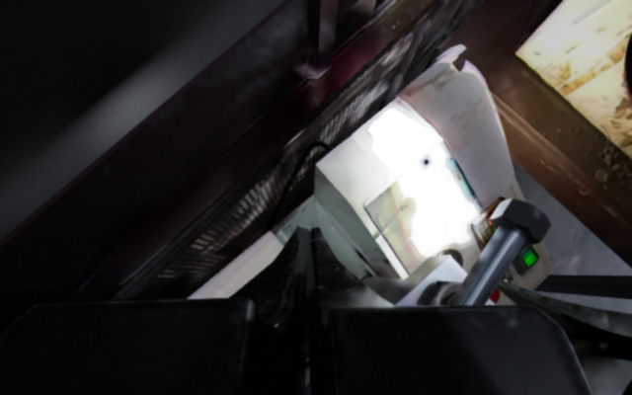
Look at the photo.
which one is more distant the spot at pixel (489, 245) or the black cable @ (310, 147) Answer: the black cable @ (310, 147)
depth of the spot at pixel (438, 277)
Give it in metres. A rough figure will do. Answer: around 0.22 m
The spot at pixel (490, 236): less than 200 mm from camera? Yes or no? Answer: no
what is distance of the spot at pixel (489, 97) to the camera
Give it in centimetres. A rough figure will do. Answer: around 39 cm
